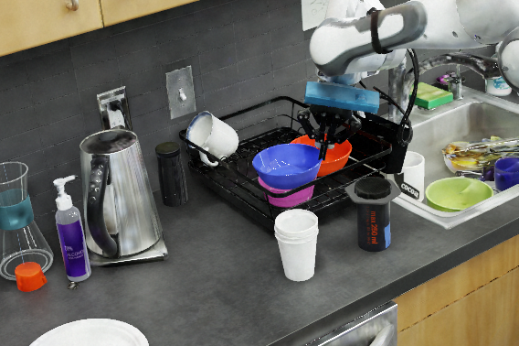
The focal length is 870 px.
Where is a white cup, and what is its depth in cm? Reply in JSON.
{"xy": [302, 256], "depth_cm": 157.3}
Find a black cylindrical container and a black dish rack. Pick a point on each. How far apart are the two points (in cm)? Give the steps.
Black cylindrical container: pixel (172, 167), depth ≈ 185.6 cm
Black dish rack: pixel (233, 169), depth ≈ 176.1 cm
Difference across the image ≈ 13.1 cm
Depth difference = 185.6 − 176.1 = 9.5 cm
Straight-line distance = √(difference across the image² + depth difference²) = √(13.1² + 9.5²) = 16.2 cm
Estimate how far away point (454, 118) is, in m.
2.22
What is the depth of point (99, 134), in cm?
170.3
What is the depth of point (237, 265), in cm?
167.0
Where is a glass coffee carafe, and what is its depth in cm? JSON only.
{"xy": [4, 178], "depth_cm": 169.5}
